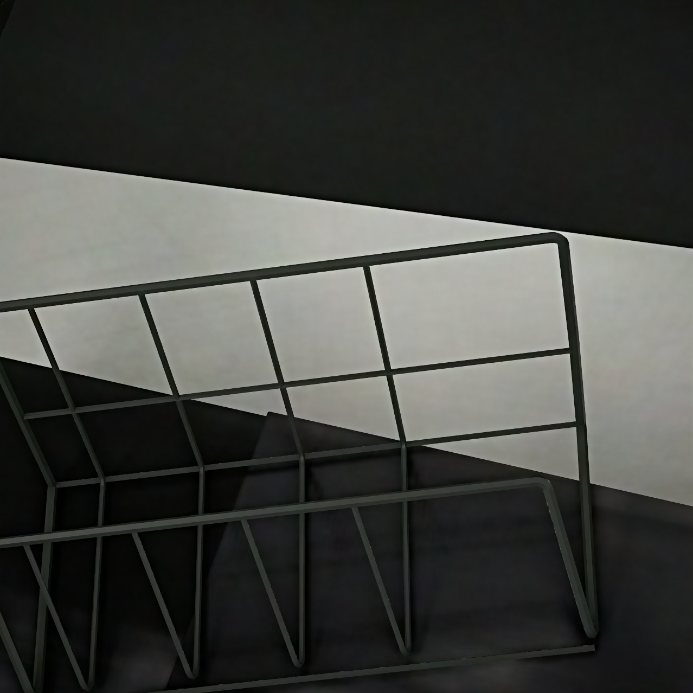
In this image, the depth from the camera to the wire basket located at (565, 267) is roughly 27.2 in.
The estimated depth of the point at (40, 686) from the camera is 29.1 in.
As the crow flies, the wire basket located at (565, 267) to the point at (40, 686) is 9.6 in.
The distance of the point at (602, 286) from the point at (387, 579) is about 22.3 in.
